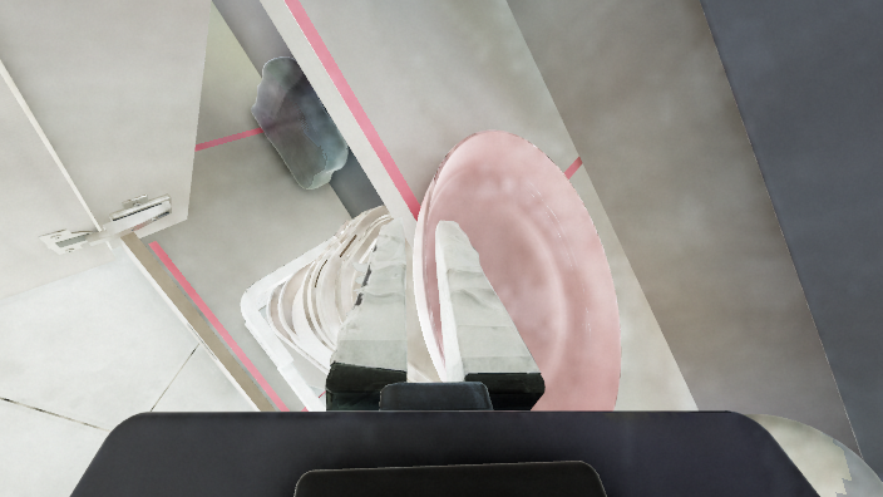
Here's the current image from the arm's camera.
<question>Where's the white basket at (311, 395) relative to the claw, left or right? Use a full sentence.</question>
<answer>To grasp the white basket at (311, 395), the jaws have to slide left.</answer>
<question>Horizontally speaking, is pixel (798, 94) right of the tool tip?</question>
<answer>Yes.</answer>
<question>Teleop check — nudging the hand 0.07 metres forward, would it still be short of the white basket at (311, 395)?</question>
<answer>No.</answer>
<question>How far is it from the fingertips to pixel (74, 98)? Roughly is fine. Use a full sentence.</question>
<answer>The Euclidean distance from the gripper fingertips to pixel (74, 98) is 0.23 metres.</answer>
